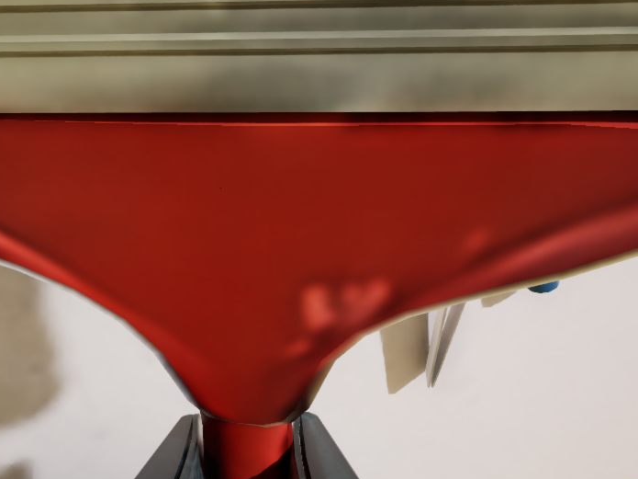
Query: Please check if the fingers are aligned to the metal tweezers at (434, 366) within 40 mm. Yes or no?
Result: No
Query: How far forward until the jaws are level with the metal tweezers at (434, 366) (mm)? Number only.
Result: 71
